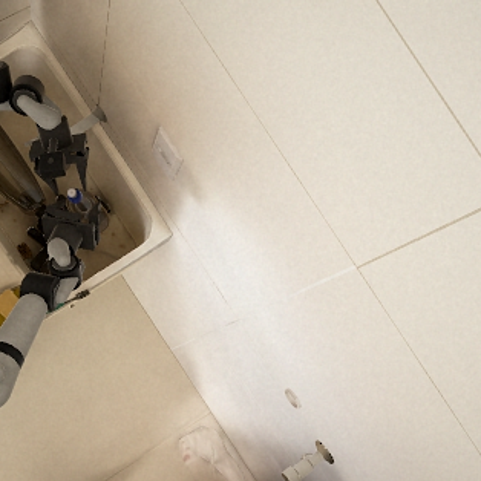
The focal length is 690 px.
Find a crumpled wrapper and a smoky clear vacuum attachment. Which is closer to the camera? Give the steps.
Crumpled wrapper: pixel (198, 448), depth ≈ 231.6 cm
Smoky clear vacuum attachment: pixel (20, 184), depth ≈ 166.1 cm
Compare the depths: 166.1 < 231.6
Closer to the camera: smoky clear vacuum attachment
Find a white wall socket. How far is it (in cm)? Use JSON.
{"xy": [160, 149], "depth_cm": 124.1}
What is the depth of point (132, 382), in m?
2.32
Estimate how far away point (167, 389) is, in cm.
234.2
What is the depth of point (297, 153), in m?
0.83
